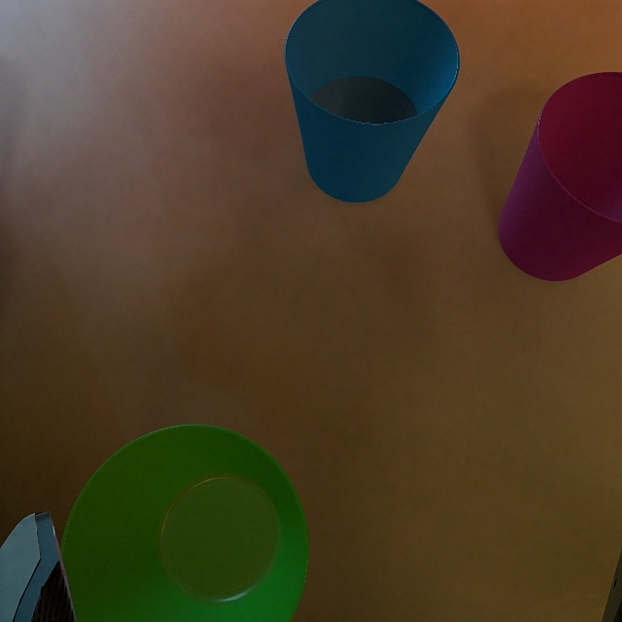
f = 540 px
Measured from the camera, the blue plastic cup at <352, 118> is 0.287 meters away.
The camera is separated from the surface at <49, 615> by 0.087 meters.
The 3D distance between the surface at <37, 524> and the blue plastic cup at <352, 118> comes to 0.247 meters.
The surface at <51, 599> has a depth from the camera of 0.088 meters.
